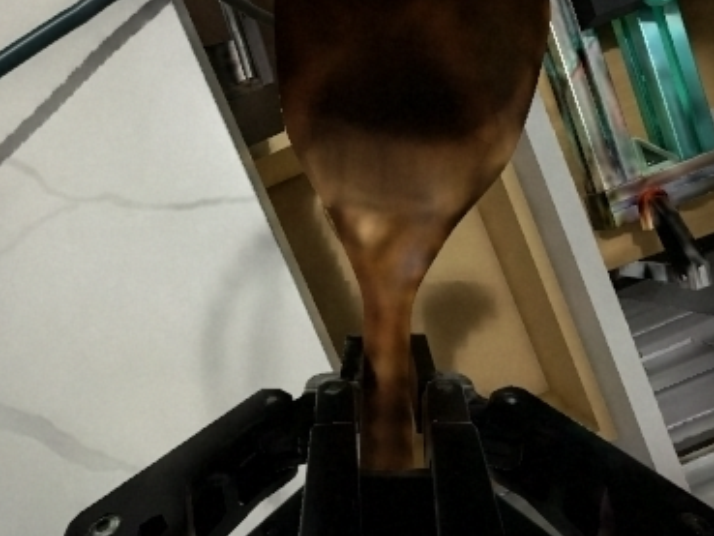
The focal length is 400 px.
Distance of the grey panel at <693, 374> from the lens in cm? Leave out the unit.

56.3

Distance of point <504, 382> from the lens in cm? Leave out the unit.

43.8

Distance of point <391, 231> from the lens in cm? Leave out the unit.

15.3

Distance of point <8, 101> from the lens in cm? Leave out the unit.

23.8

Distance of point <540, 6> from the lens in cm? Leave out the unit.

8.8

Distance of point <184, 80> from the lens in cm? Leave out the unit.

23.3

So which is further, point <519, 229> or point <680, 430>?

point <680, 430>

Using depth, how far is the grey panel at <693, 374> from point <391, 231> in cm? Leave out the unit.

65.7

